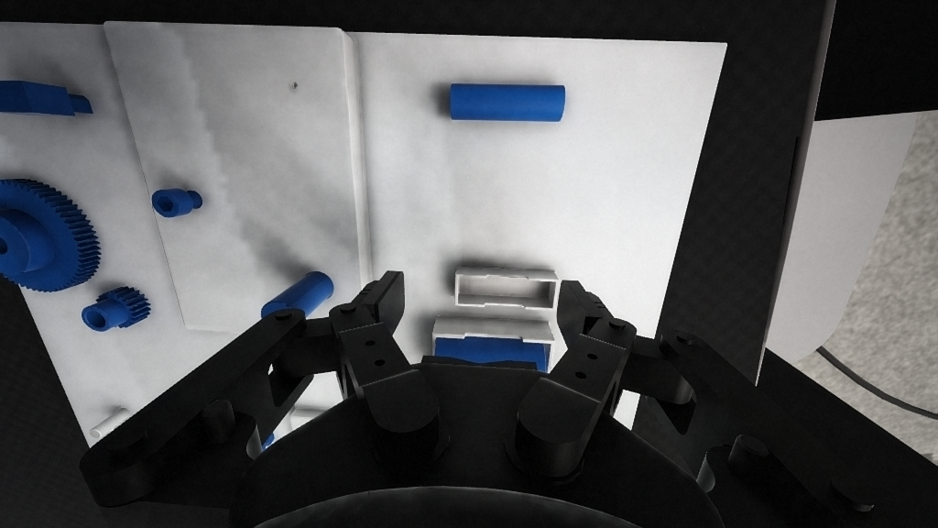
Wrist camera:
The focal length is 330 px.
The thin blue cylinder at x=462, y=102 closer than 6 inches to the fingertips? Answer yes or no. Yes
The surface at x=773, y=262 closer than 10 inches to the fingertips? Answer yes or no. Yes
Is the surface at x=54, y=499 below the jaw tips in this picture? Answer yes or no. Yes
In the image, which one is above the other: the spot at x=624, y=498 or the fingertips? The fingertips
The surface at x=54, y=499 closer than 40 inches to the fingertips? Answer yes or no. Yes
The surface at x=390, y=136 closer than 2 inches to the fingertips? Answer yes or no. No
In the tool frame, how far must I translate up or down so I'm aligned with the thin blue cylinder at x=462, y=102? Up: 3.3 inches
